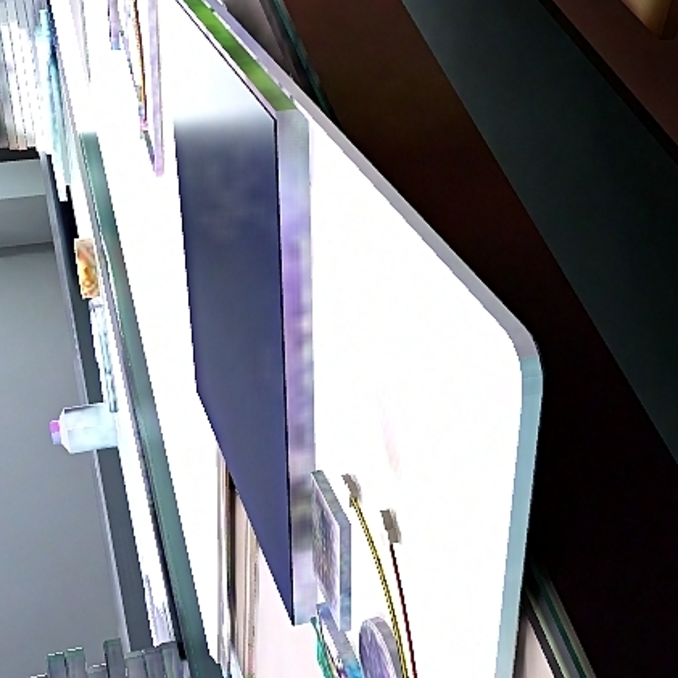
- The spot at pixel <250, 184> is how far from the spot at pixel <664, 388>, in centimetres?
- Close to 139.8 cm.
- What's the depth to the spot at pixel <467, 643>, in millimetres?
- Its depth is about 202 mm.
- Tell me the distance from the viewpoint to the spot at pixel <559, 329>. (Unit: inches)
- Around 8.6 in.
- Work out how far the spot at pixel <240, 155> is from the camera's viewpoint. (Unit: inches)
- I'd estimate 11.1 in.
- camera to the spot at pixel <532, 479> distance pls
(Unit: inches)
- It's roughly 6.5 in from the lens.
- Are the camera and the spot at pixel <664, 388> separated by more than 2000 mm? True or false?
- false
